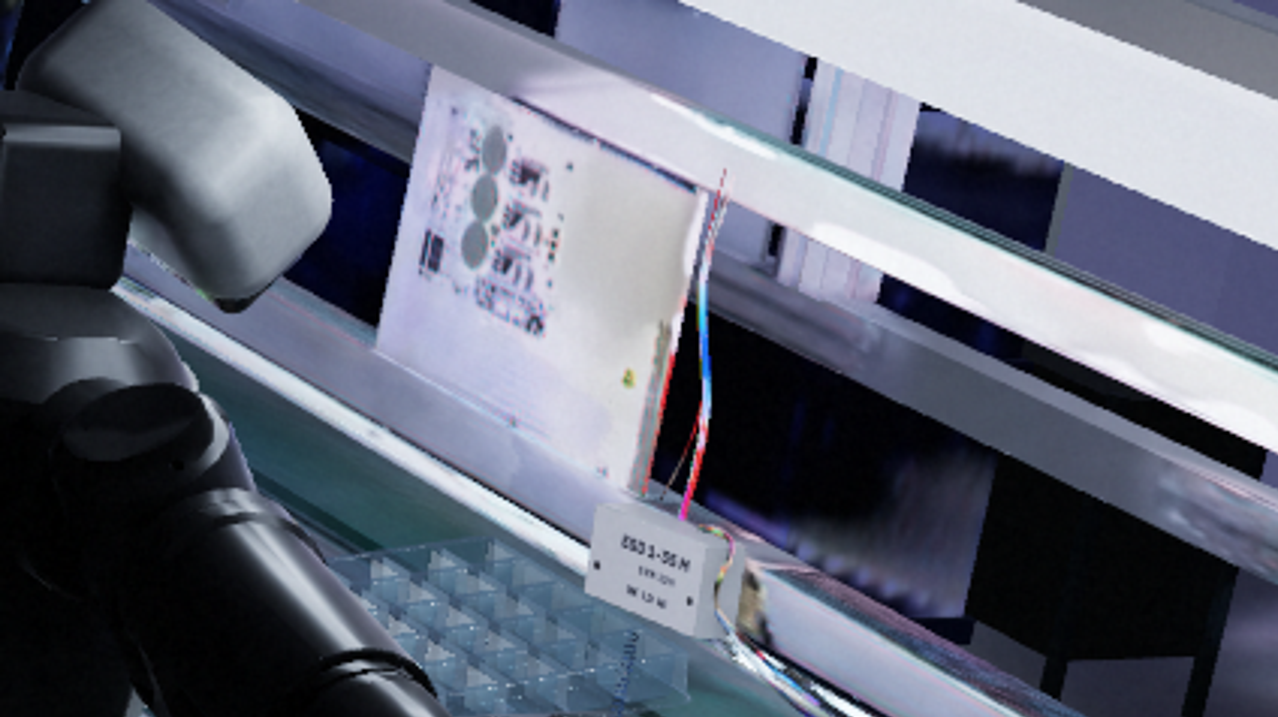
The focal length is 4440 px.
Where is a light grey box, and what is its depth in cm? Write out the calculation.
Position in the image: (673, 561)
Opposite edges: (644, 617), (682, 521)
Apparent size = √((682 − 644)² + (617 − 521)²) = 103 px
Real size ≈ 5.6 cm
Distance from the camera = focal length × real size / apparent size = 4440 × 5.6 / 103 = 241.4 cm
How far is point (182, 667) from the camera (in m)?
1.97
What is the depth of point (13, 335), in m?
2.11
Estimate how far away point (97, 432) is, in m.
2.05
